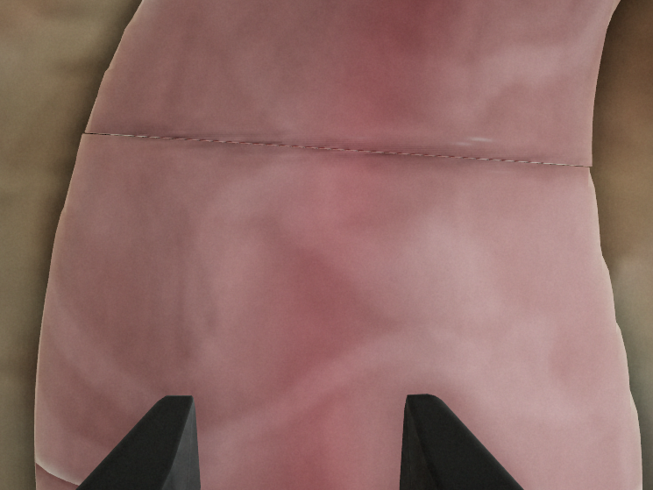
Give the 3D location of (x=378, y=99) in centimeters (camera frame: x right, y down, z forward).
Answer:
(0.6, -1.8, 13.3)

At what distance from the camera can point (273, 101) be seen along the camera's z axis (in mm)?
132

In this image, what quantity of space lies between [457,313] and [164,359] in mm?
37

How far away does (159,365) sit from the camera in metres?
0.135

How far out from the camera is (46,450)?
145 millimetres

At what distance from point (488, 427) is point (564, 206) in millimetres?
30

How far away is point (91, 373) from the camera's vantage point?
0.139 metres

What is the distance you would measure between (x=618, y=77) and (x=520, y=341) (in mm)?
50

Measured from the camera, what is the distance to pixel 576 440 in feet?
0.458

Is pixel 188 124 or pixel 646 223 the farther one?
pixel 646 223

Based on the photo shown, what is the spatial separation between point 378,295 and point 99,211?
3.8cm

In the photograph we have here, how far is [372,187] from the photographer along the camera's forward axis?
13.4 centimetres

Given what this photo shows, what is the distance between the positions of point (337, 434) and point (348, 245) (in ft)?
0.078

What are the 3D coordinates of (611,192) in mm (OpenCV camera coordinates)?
(43, -8, 165)

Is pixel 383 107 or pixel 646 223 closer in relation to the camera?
pixel 383 107

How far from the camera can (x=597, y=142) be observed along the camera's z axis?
0.165m

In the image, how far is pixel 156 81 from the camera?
137 mm

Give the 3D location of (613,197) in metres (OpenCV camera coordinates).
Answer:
(0.044, -0.007, 0.165)

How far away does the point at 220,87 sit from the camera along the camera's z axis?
13.3 centimetres
